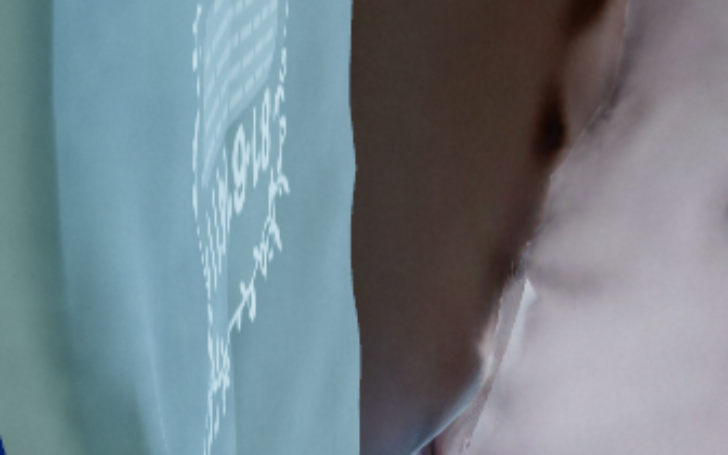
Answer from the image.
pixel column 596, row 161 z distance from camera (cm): 48.6
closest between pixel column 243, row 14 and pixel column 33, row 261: pixel column 33, row 261
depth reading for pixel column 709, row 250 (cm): 48.0
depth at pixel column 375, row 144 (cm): 43.0
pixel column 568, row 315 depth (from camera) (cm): 50.4
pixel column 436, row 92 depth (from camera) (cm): 44.3
